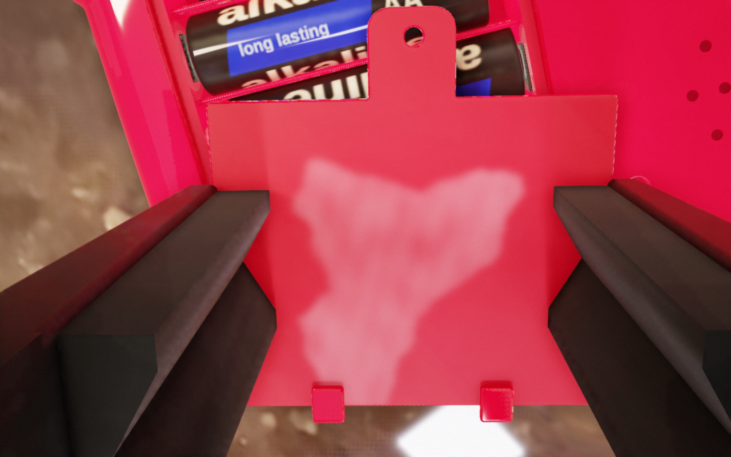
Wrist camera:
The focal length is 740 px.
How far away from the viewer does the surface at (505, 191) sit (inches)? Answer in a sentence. Looking through the camera, the surface at (505, 191) is about 4in away.
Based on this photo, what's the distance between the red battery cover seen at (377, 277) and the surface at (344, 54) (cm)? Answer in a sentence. Between the red battery cover seen at (377, 277) and the surface at (344, 54), the distance is 4cm.
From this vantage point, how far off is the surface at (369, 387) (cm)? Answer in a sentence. From the lens, the surface at (369, 387) is about 11cm away.
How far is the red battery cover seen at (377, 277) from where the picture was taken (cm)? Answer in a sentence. The camera is separated from the red battery cover seen at (377, 277) by 11cm.
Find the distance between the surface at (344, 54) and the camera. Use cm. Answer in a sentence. The range from the camera to the surface at (344, 54) is 12cm.
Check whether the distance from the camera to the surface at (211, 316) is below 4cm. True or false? False
